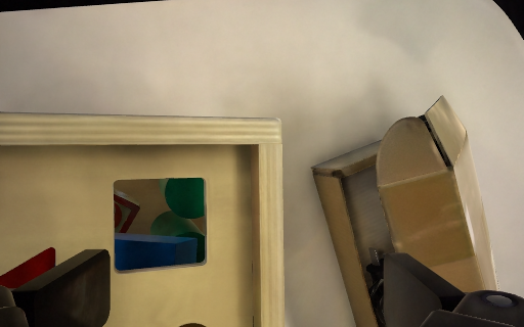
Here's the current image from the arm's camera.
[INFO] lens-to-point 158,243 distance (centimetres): 16.8
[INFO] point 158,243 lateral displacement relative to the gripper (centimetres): 4.2 left
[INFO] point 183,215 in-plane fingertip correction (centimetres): 3.8 left and 0.7 up
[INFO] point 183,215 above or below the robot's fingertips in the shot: above
